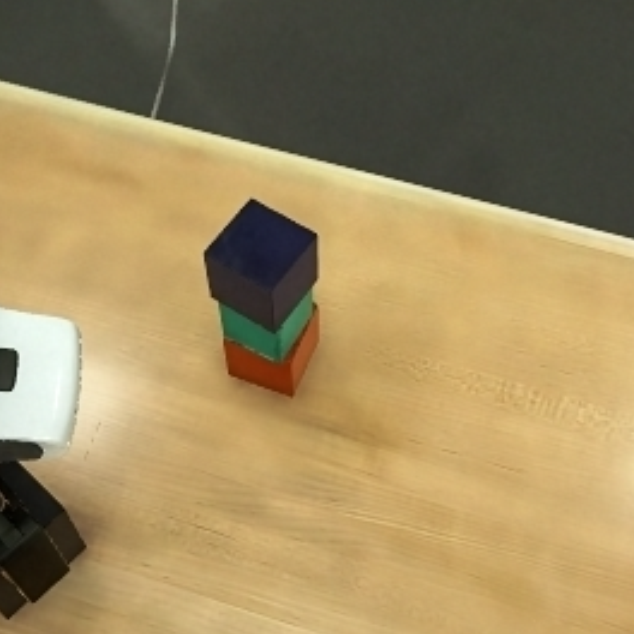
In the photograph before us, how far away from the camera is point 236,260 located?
0.625 meters

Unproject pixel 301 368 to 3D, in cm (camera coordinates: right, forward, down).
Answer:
(-1.1, 73.7, 3.6)

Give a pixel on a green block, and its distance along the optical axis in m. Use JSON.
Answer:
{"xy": [282, 337], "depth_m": 0.669}

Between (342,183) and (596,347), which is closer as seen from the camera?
(596,347)

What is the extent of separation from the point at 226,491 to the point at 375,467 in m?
0.101

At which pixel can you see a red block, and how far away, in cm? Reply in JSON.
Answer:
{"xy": [279, 383], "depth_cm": 73.0}

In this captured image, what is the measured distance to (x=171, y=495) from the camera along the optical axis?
705mm

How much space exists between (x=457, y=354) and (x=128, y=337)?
23.7 centimetres

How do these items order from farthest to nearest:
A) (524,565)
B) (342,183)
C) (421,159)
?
(421,159), (342,183), (524,565)

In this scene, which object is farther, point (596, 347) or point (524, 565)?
point (596, 347)

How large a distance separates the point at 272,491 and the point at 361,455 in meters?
0.065

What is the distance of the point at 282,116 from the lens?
219.8cm

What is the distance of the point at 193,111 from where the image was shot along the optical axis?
2.204 meters

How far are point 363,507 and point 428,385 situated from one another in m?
0.103

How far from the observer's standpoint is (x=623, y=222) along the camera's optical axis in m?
2.063

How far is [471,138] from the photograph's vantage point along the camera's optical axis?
217.1 cm

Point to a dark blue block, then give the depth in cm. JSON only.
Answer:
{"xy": [260, 255], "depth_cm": 62.7}

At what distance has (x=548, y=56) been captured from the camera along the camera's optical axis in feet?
7.513

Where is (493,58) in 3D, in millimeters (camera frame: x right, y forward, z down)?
(377, 2285, -552)

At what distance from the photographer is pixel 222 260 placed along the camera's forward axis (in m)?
0.625
